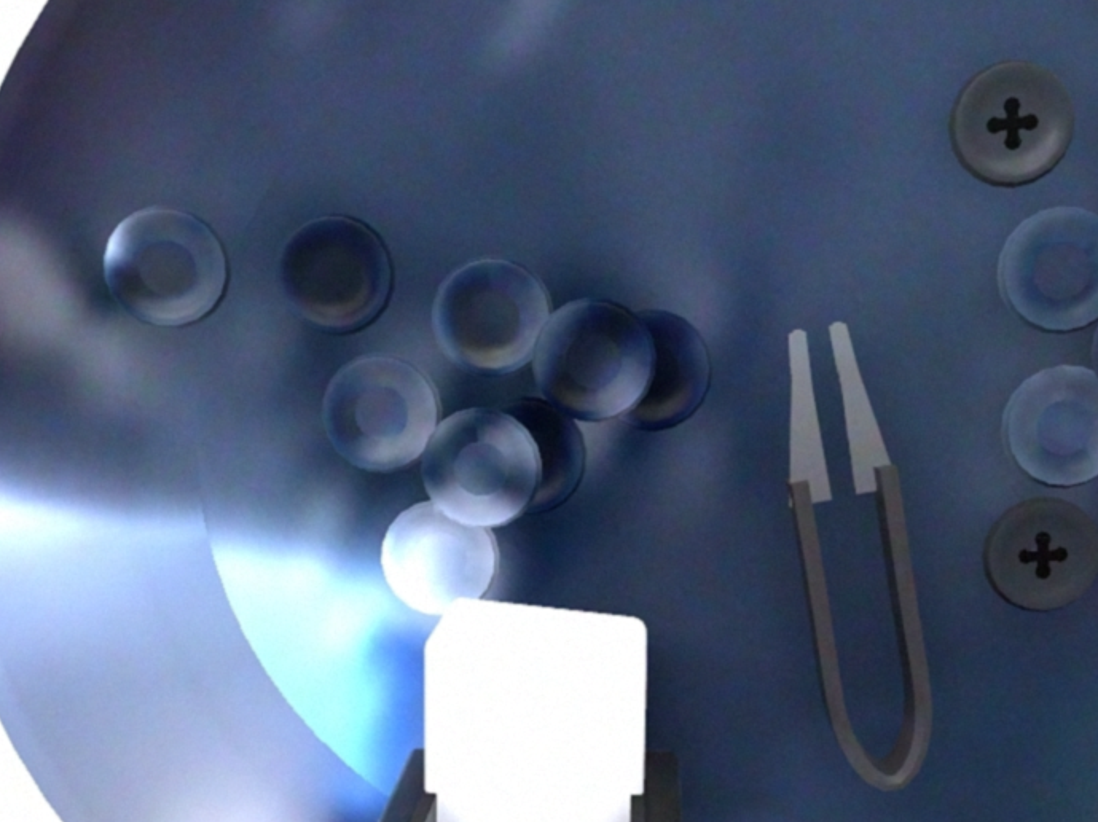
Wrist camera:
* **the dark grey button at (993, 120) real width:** 0.7 in
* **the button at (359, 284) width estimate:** 0.8 in
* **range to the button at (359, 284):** 6.7 in
